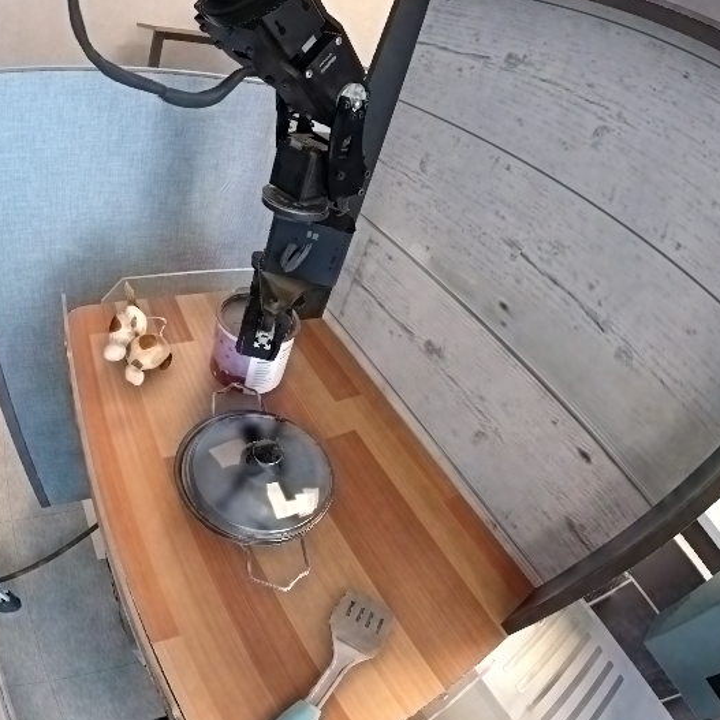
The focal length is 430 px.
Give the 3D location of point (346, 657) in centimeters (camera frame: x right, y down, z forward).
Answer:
(-0.1, 15.9, 19.0)

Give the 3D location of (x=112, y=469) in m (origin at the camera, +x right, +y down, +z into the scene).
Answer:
(-0.154, 0.074, 0.233)

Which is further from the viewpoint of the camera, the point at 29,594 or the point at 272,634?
the point at 29,594

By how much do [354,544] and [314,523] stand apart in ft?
0.165

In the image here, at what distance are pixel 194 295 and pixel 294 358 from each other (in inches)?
4.69

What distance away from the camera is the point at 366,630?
0.210m

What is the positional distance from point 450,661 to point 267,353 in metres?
0.235

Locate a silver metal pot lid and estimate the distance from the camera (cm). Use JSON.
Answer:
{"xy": [246, 495], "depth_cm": 21.6}

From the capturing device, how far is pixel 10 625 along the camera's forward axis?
1.410 ft

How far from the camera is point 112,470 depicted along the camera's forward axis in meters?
0.233

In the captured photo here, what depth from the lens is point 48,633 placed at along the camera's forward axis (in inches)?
18.02

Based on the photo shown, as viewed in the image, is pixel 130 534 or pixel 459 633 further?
pixel 459 633

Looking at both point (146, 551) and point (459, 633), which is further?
point (459, 633)

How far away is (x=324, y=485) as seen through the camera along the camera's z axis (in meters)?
0.242

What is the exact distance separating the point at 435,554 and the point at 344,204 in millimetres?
237

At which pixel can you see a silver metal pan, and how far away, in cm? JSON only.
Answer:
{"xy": [187, 440], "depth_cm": 24.0}

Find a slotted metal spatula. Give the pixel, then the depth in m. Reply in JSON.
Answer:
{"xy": [349, 641], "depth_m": 0.197}

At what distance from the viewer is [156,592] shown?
0.192 meters

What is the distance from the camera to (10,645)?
406 mm

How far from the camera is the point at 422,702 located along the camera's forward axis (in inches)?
7.62
